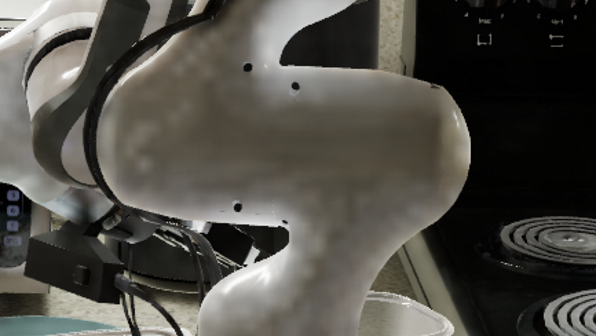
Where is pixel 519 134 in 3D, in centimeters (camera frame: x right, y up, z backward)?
(22.5, 3.4, -292.1)

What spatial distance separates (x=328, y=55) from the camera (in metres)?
2.709

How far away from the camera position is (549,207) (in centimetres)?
291.6

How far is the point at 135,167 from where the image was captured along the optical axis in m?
1.939

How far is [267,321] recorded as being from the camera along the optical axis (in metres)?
1.951

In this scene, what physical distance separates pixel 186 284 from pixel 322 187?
0.847 m

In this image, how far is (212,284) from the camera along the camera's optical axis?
6.768ft

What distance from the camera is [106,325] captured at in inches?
102.82

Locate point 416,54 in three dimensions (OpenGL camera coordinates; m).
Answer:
(0.118, 0.113, -2.862)

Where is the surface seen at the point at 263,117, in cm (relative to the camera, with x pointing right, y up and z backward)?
(-2.3, 3.4, -192.3)

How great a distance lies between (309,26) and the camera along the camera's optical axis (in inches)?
106.13

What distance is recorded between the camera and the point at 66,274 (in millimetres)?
2424

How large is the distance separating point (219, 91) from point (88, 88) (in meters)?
0.329

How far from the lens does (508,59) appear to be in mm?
2873
